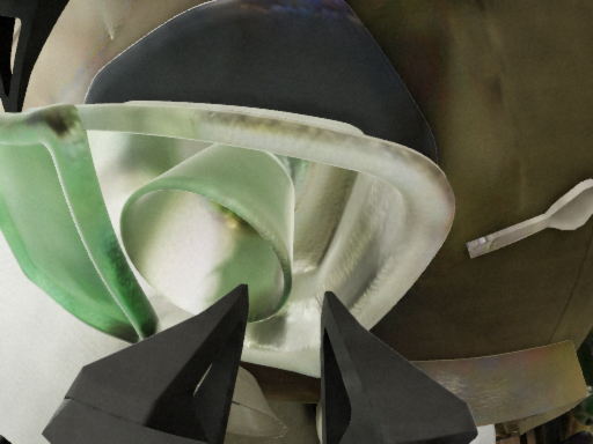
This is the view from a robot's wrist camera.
What translation, sideways and vertical only, points the jaws at the spoon @ (570, 207)? Answer in a sentence.

Aiming the tool tip at the spoon @ (570, 207) without moving forward requires 18 cm to the right and 3 cm up.

How far off is the spot at (360, 105) from the fingertips in each gripper direction? Answer in a sentence.

Expressed in the hand's own frame, the displacement to the spot at (360, 105) is 3 cm to the right, 7 cm up and 5 cm forward.

how much sideways and how much vertical for the gripper to target the spot at (569, 201)
Answer in a sentence.

Getting the TCP in line with the spot at (569, 201) takes 17 cm to the right and 3 cm up.

gripper pushed 8 cm where it points... still short of the spoon @ (570, 207)? Yes or no?

no

Align with the spot at (328, 195): left or right? Answer in a sentence.

Compared with the jaws, the spot at (328, 195) is off to the right.

How far does the arm still need to advance before the fingertips are even with the spot at (328, 195)? Answer in a sentence.

The approach-axis offset between the TCP and the spot at (328, 195) is 6 cm.

